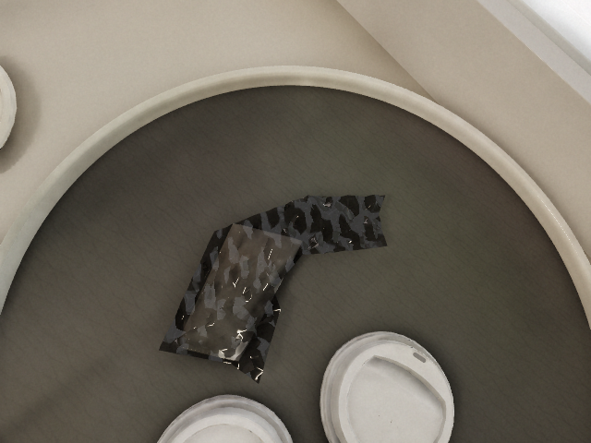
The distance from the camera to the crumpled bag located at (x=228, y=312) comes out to 0.239 meters.
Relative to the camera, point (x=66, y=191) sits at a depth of 0.264 meters.
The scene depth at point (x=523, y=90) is 0.286 meters.
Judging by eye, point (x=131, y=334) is 0.239 meters from the camera.
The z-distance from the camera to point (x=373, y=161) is 0.303 meters.
